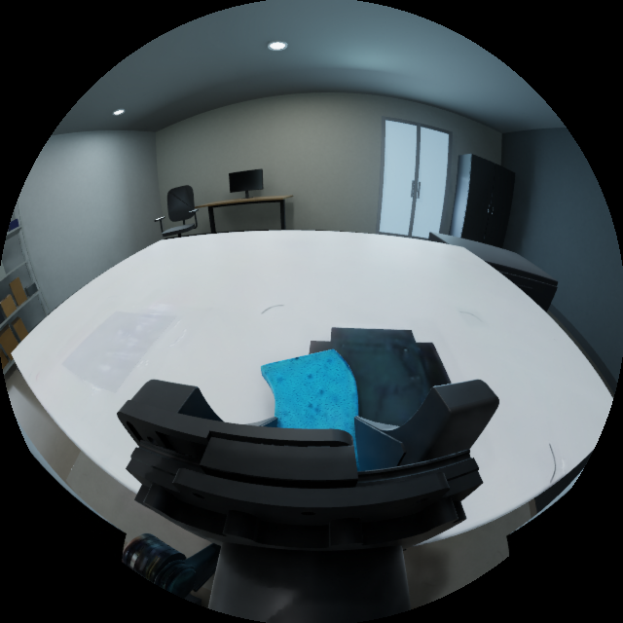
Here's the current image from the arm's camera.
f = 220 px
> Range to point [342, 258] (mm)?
Approximately 477 millimeters.
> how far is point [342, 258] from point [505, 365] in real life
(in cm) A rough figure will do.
Approximately 39 centimeters.
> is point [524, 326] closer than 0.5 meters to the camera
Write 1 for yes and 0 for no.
1
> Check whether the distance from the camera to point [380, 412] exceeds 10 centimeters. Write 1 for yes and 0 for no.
1
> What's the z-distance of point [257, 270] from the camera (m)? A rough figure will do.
Approximately 0.42 meters.
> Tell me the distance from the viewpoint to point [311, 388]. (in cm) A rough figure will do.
Approximately 16 centimeters.
